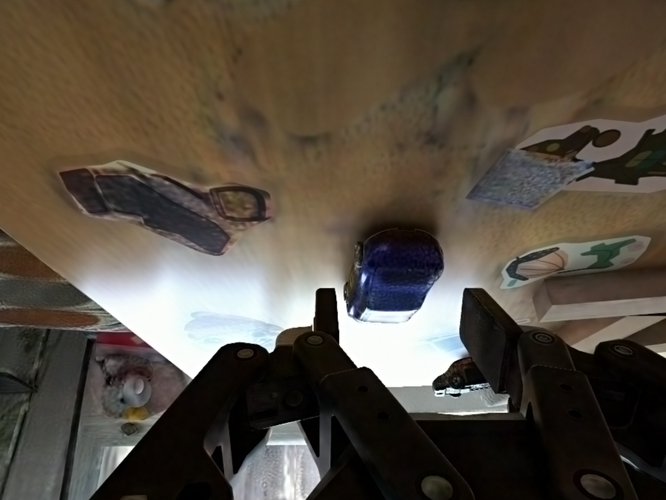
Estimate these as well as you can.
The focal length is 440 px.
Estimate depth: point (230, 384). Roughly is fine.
0.10m or so.
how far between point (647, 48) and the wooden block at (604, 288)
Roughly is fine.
About 0.14m, straight-line.
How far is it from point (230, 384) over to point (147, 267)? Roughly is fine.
About 0.11m apart.
